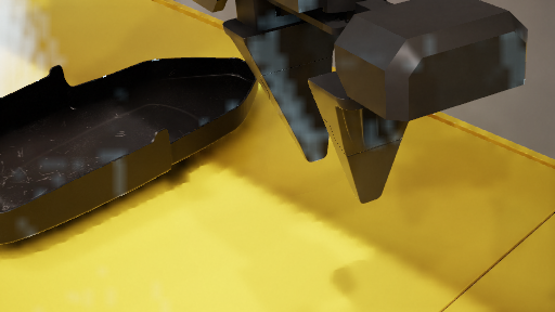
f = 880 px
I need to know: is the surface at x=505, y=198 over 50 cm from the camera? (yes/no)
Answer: yes
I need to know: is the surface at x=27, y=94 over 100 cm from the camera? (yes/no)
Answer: no
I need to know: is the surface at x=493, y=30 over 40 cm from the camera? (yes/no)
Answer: no
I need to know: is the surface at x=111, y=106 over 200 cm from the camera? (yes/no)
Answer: no
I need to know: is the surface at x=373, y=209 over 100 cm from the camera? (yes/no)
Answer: no
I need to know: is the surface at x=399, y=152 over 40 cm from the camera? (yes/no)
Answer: yes
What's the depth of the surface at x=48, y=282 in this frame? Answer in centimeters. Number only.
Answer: 59.9
